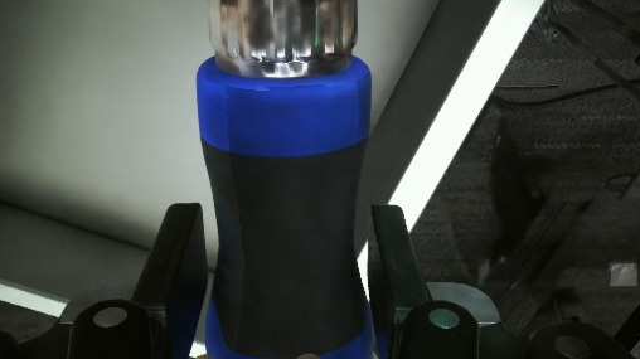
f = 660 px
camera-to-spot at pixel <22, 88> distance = 330 mm
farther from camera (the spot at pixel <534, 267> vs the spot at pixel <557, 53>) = the spot at pixel <534, 267>
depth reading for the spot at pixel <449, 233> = 1181 mm
